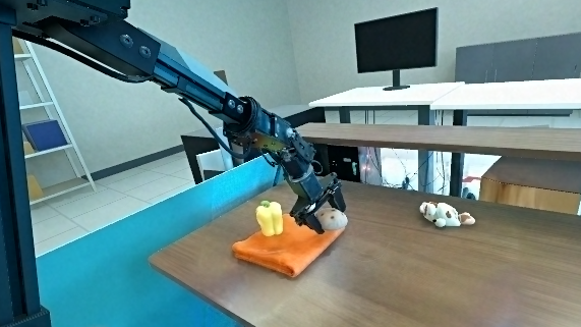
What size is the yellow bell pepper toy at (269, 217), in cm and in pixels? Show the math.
Physical size ≈ 6.2 cm
Edges: (267, 200), (272, 235)
Size in pixels = √((272 - 267)² + (235 - 200)²) = 35 px
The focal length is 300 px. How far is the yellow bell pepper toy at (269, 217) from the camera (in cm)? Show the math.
Depth = focal length × physical size / size in pixels = 300 × 6.2 / 35 = 53.1 cm
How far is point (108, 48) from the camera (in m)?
0.212
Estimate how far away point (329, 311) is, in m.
0.391
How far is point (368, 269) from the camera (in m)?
0.456
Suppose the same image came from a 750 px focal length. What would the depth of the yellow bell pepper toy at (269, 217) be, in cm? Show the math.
Depth = focal length × physical size / size in pixels = 750 × 6.2 / 35 = 132.9 cm
